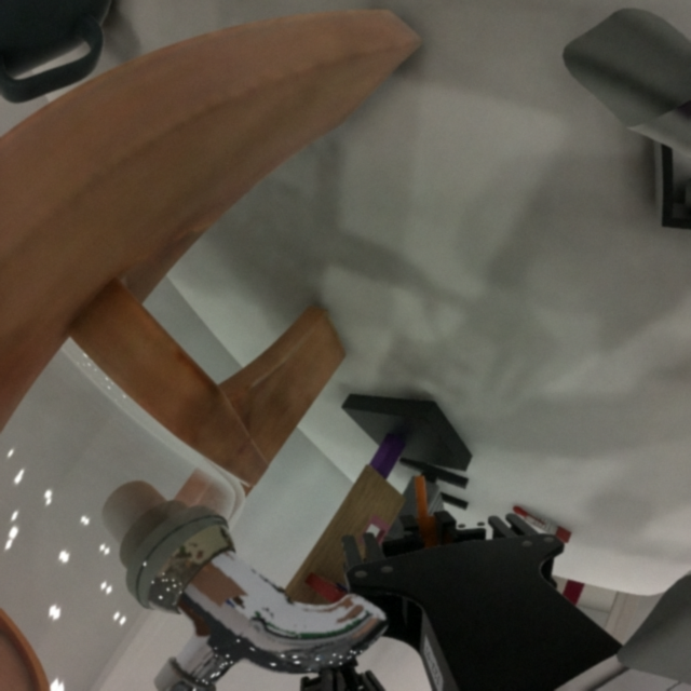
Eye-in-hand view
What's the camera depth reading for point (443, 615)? about 7.5cm
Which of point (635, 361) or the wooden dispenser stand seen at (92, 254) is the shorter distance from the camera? the wooden dispenser stand seen at (92, 254)
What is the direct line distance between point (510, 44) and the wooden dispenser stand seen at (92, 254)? about 9.8cm
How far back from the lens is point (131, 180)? about 2.9cm
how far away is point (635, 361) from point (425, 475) about 22.9cm
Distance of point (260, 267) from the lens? about 19.8cm
